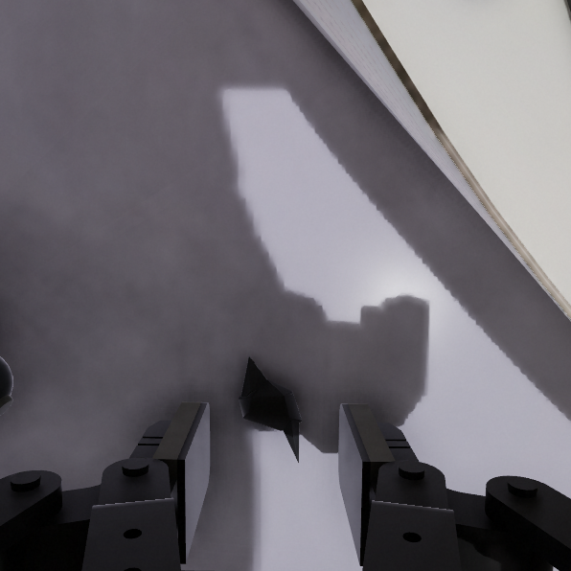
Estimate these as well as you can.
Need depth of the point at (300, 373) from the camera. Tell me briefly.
The point at (300, 373) lies at roughly 0.167 m from the camera.

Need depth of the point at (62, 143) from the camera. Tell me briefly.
The point at (62, 143) lies at roughly 0.155 m from the camera.

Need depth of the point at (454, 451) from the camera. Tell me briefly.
The point at (454, 451) lies at roughly 0.172 m from the camera.

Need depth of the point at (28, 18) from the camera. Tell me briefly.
The point at (28, 18) lies at roughly 0.150 m from the camera.

